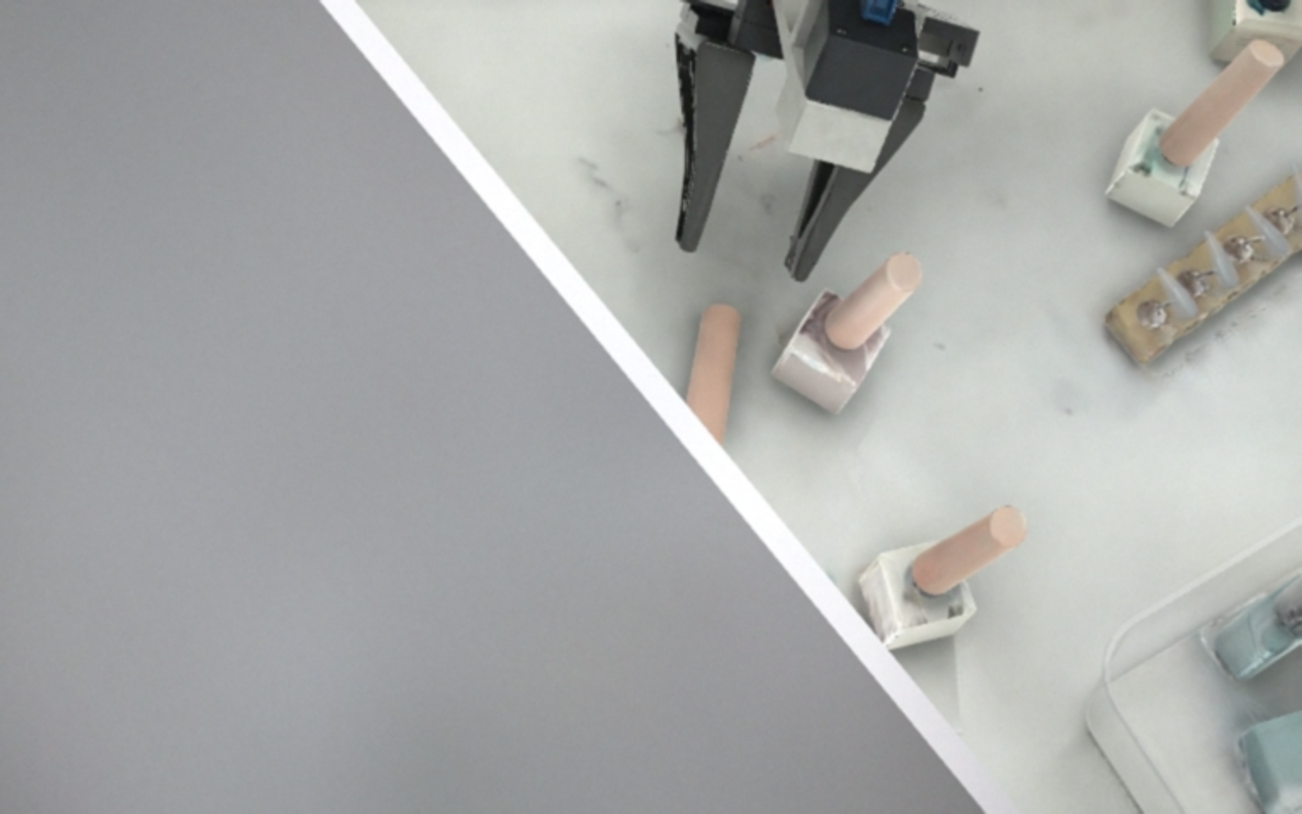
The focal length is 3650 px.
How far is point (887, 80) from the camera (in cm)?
112.7
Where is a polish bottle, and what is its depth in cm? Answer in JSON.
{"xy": [807, 368], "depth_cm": 126.7}
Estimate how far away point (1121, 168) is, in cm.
133.3
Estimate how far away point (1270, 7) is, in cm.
135.2
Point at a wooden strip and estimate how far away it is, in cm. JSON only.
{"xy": [1218, 280], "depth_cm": 130.7}
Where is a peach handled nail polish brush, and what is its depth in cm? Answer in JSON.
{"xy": [717, 341], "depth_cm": 127.0}
